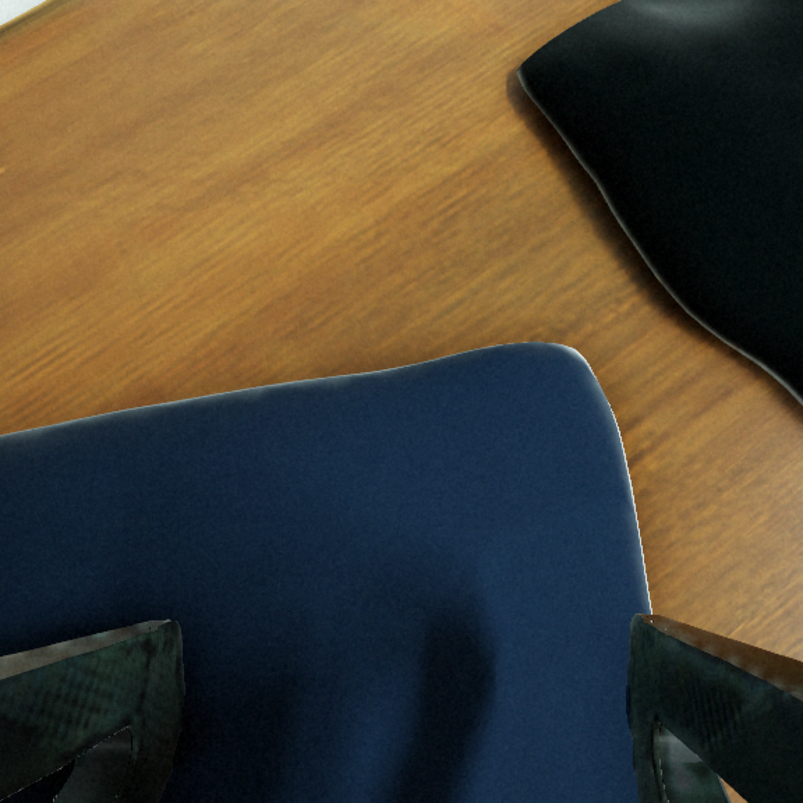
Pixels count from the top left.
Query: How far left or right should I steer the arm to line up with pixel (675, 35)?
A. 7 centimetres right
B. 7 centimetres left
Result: A. 7 centimetres right
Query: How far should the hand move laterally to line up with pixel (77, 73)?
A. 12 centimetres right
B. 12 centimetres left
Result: B. 12 centimetres left
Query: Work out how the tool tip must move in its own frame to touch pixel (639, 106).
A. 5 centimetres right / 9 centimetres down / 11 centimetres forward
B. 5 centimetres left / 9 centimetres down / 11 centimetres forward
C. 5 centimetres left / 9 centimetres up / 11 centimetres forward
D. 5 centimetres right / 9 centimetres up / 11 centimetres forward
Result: D. 5 centimetres right / 9 centimetres up / 11 centimetres forward
